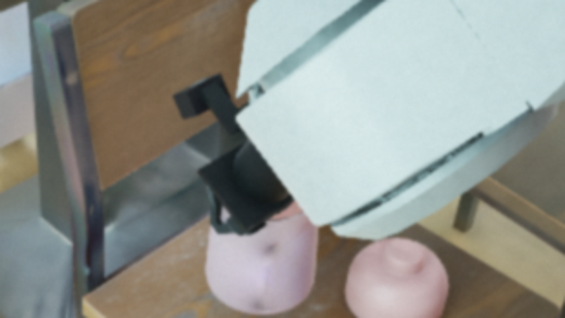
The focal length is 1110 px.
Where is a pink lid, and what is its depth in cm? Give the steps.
Location: (401, 291)
Endpoints: (349, 273), (445, 298)
Apparent span = √((445 - 349)² + (298 - 273)²) = 99 px
Physical span ≈ 10.4 cm
Distance = focal length × physical span / apparent span = 1110 × 10.4 / 99 = 116.6 cm
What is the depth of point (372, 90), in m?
0.386
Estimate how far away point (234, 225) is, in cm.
96.2
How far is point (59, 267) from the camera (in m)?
1.753
